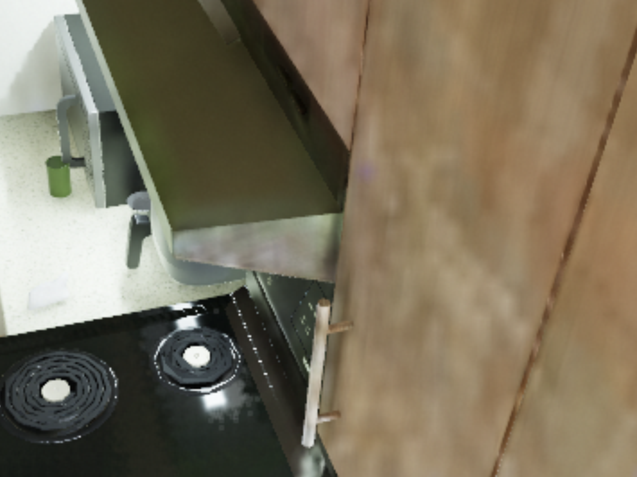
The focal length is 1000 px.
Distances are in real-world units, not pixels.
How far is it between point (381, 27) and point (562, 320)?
0.293 metres

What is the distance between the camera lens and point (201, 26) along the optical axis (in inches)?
46.73

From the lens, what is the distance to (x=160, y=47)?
1.178m

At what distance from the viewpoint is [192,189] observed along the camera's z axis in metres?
0.995

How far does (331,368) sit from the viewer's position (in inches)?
40.64

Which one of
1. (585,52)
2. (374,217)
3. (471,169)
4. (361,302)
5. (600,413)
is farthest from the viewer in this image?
(361,302)

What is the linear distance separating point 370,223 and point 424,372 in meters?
0.140

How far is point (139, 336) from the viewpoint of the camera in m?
1.939

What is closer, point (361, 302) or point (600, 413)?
point (600, 413)

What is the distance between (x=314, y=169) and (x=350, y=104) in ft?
0.414

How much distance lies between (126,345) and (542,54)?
4.839 ft

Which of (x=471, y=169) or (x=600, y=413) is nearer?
(x=600, y=413)

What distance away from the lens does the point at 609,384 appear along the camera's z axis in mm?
554

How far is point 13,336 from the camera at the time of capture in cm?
190.0

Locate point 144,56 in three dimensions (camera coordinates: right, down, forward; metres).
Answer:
(-0.203, -0.212, 1.174)

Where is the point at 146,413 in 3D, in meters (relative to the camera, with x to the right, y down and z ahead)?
(-0.312, 0.317, 1.796)

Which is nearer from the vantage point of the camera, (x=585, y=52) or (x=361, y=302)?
(x=585, y=52)

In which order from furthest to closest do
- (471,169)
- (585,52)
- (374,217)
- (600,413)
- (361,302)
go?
(361,302) → (374,217) → (471,169) → (600,413) → (585,52)

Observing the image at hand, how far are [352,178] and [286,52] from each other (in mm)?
188

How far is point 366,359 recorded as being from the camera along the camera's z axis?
924 millimetres

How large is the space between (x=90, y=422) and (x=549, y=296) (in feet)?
4.430

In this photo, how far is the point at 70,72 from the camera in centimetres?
227.1

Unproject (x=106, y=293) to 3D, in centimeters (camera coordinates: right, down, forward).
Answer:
(-44.4, 11.5, 208.9)
